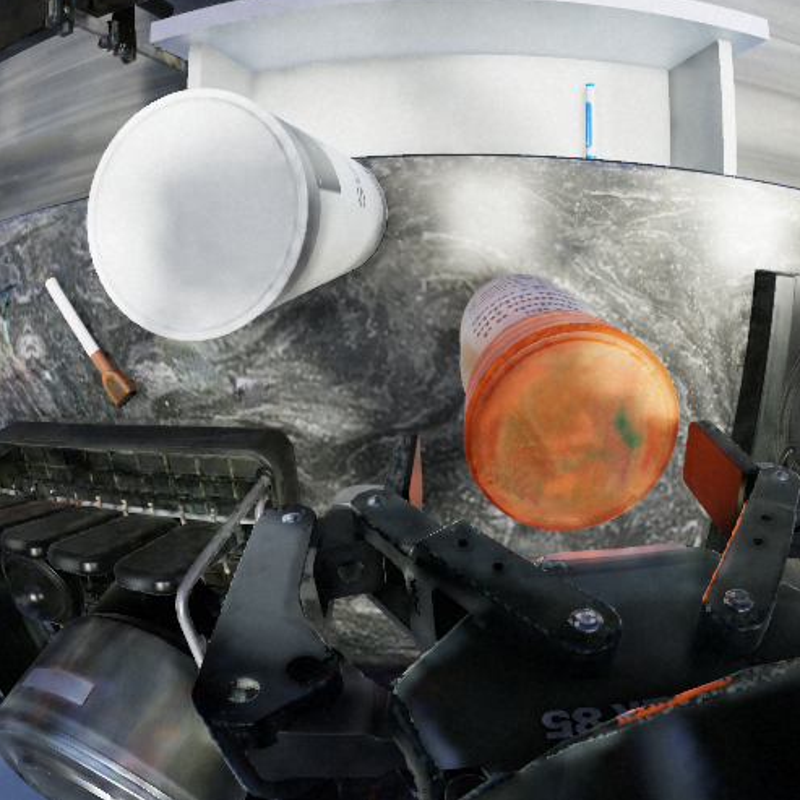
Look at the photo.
Does the point at [158, 338] appear on the right-hand side relative to the gripper?
No
If I want the fingers aimed exactly at the point at [791, 578], how do I shift them without going forward?
213 millimetres right, 152 millimetres down
Relative to the gripper, how far over to the left or right is the point at [791, 349]?
207 millimetres right
if the hand moves 67 millimetres straight ahead, does it still fall short of the point at [791, 349]
Yes
How much more forward travel do the fingers need to be level with the point at [158, 338]?
Approx. 166 millimetres
How far away along the pointing direction is the point at [791, 578] from the gripper fingertips?
Approx. 84 millimetres
